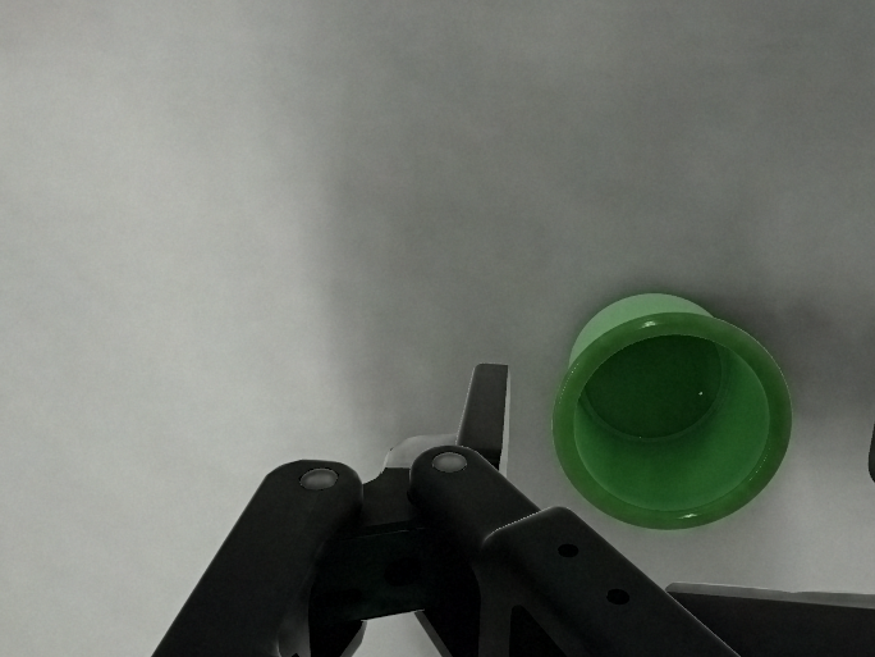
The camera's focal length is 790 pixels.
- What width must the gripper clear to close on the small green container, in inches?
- Probably around 2.2 in.
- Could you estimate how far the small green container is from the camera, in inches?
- I'd estimate 8.0 in.
